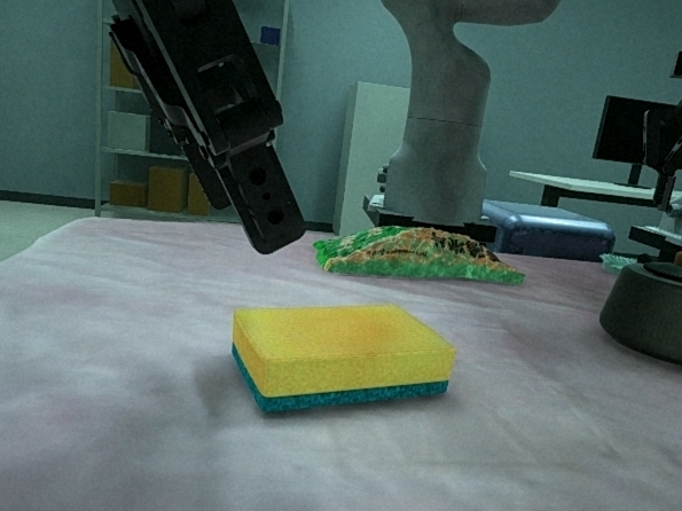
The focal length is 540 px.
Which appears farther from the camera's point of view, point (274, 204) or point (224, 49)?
point (274, 204)

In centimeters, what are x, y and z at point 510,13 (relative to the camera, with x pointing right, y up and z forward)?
(22.4, 32.0, 71.3)

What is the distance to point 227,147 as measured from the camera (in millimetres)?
168

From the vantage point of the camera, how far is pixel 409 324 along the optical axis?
0.30m

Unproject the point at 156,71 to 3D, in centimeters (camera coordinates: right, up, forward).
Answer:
(-6.5, 6.5, 18.9)

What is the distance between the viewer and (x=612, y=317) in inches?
15.73

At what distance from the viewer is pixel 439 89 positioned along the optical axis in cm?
72.8

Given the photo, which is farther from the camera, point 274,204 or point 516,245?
point 516,245

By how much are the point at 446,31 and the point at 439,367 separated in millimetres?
572

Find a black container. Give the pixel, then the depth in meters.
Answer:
(679, 309), 0.363 meters

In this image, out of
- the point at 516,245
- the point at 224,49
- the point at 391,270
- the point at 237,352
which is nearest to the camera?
the point at 224,49

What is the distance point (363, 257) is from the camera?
0.51 m

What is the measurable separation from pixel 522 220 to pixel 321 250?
478mm

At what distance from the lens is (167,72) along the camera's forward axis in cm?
19.7

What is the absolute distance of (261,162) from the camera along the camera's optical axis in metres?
0.19

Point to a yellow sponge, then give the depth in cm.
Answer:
[326, 364], 24.9 cm

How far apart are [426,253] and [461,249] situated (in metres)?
0.04

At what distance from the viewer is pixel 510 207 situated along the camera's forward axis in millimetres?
962

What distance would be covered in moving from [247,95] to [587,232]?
2.761 feet
